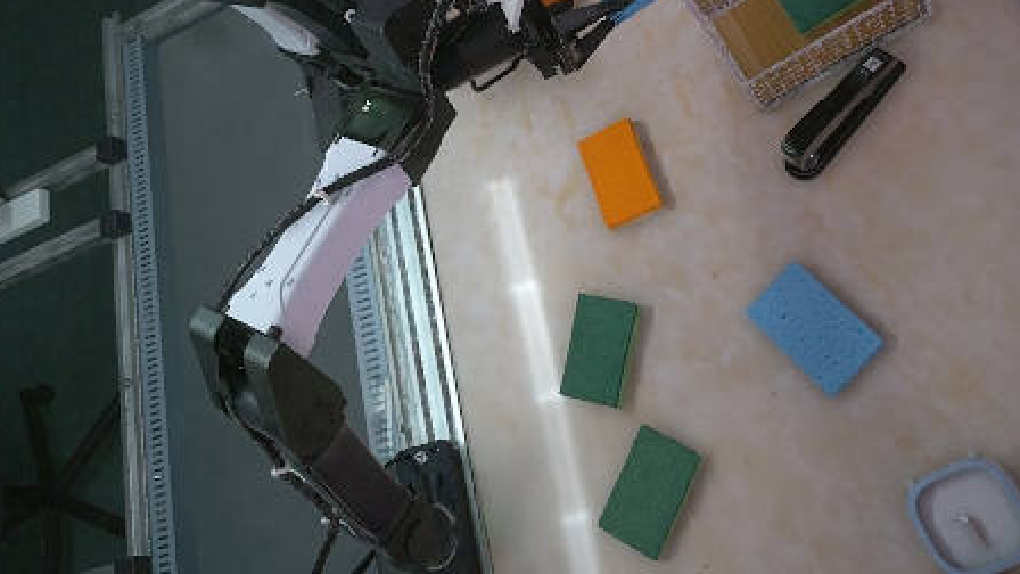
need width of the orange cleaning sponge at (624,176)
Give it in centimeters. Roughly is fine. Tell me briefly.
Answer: Roughly 7 cm.
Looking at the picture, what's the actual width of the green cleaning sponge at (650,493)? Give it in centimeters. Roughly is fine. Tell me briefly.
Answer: I'd put it at 7 cm.
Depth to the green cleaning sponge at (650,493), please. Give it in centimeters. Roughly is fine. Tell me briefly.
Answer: Its depth is about 104 cm.
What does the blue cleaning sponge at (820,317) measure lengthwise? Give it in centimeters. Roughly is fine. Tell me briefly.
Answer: It measures roughly 12 cm.
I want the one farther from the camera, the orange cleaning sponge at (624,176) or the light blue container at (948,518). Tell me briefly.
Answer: The orange cleaning sponge is farther.
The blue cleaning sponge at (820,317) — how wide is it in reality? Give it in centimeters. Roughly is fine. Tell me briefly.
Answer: Roughly 7 cm.
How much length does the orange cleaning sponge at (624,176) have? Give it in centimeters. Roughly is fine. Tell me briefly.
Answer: Probably 11 cm.
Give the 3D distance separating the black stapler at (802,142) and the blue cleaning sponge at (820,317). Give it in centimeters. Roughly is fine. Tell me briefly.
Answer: Roughly 17 cm in a straight line.
